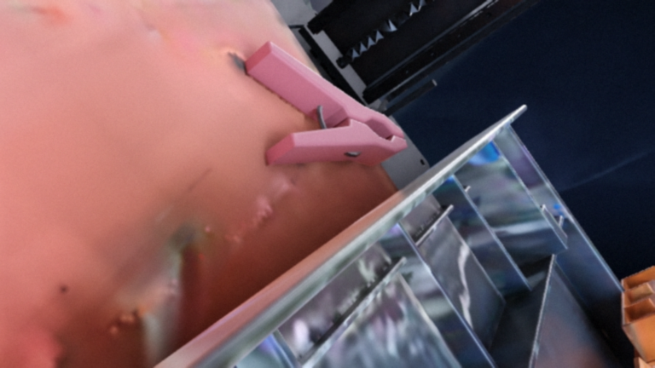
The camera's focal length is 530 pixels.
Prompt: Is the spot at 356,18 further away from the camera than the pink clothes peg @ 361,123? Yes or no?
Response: yes

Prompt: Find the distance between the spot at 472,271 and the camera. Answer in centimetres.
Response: The camera is 16 centimetres from the spot at 472,271.

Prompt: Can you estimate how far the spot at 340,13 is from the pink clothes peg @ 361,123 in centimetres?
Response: It's about 58 centimetres.

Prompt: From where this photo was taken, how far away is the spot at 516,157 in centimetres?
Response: It's roughly 23 centimetres from the lens.

